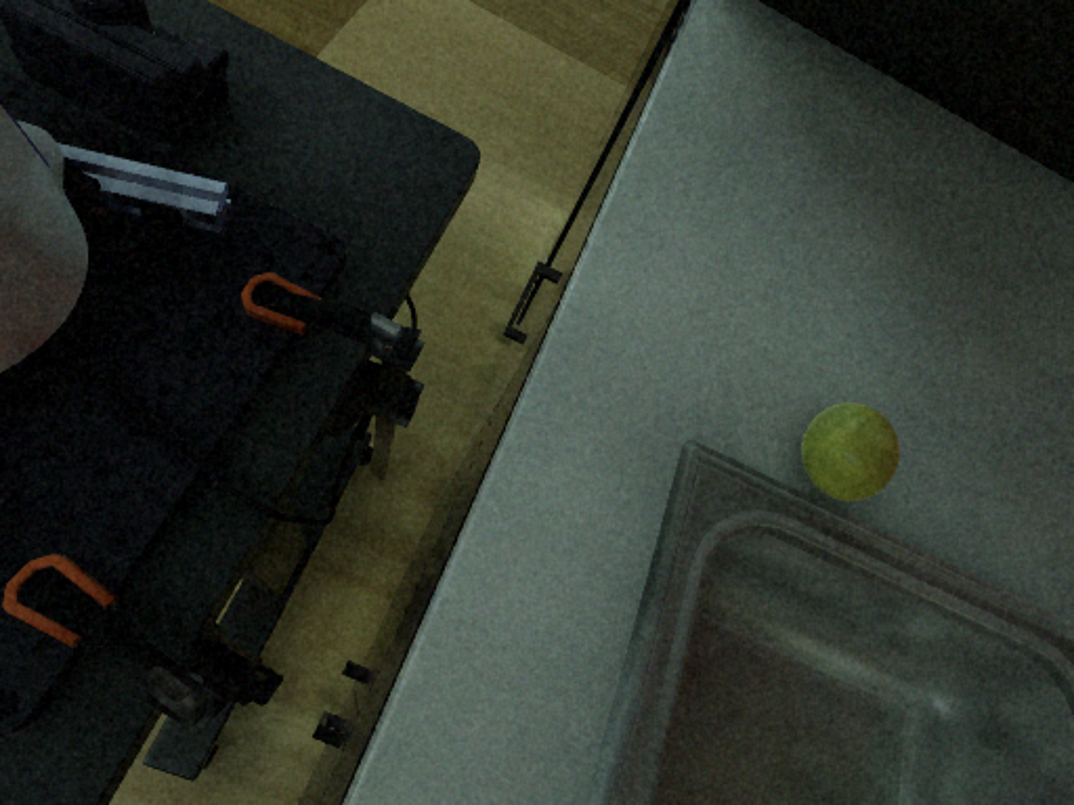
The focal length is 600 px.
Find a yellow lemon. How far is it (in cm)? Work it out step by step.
Position in the image: (856, 447)
Edge pixels: (816, 486), (884, 417)
Size in pixels = √((884 - 816)² + (486 - 417)²) = 97 px
True size ≈ 6.1 cm
Distance = focal length · true size / size in pixels = 600 · 6.1 / 97 = 37.7 cm
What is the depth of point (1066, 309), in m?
0.583
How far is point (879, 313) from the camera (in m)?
0.506
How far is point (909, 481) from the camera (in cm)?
44.6
